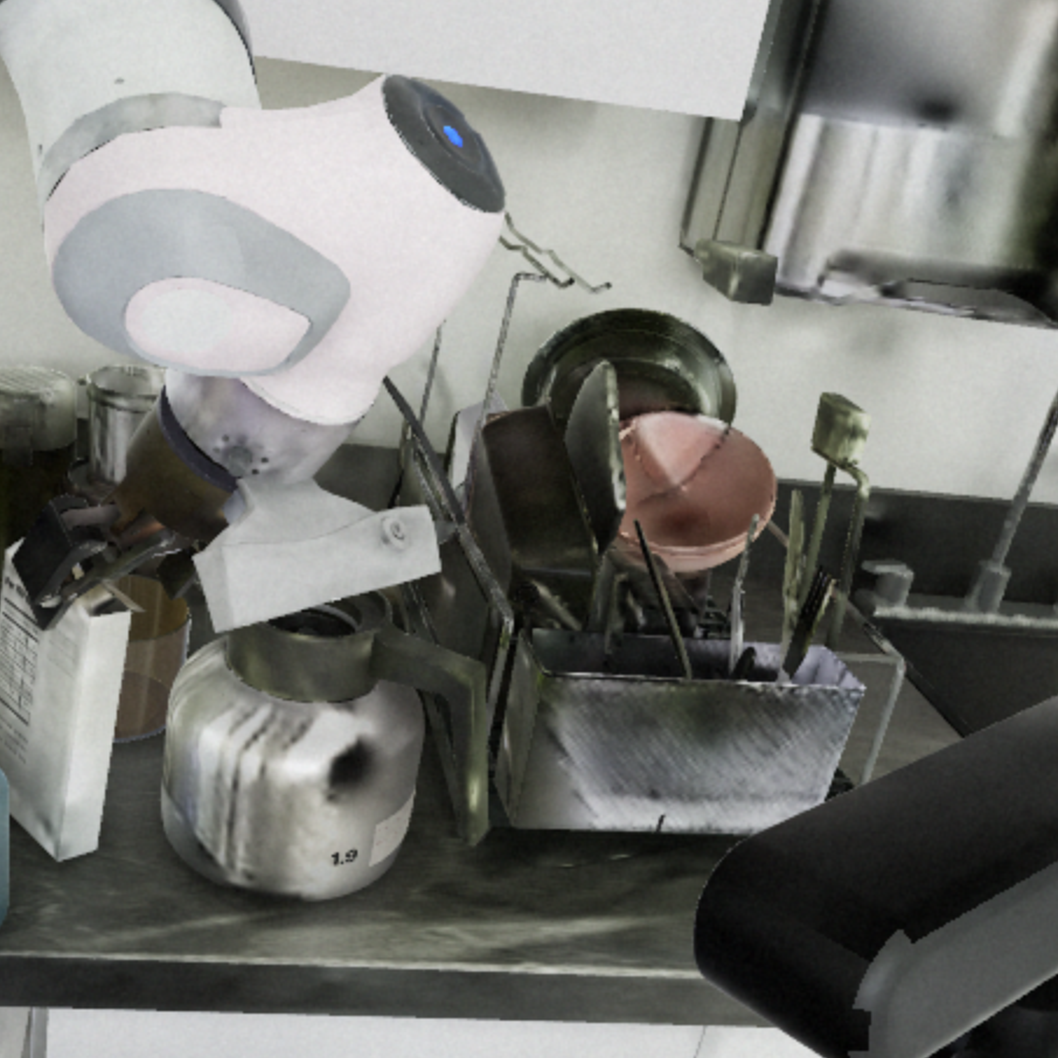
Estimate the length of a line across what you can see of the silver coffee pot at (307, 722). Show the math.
Actual size ≈ 21.0 cm
Edges: (161, 798), (485, 705)
Apparent size = √((485 − 161)² + (798 − 705)²) = 337 px
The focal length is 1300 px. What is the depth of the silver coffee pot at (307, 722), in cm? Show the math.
Distance from the camera = focal length × actual size / apparent size = 1300 × 21.0 / 337 = 81.0 cm
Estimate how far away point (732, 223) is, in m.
1.057
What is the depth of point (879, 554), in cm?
134.3
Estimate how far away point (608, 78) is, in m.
0.822
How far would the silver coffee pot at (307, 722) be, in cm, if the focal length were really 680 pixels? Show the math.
Distance from the camera = focal length × actual size / apparent size = 680 × 21.0 / 337 = 42.4 cm
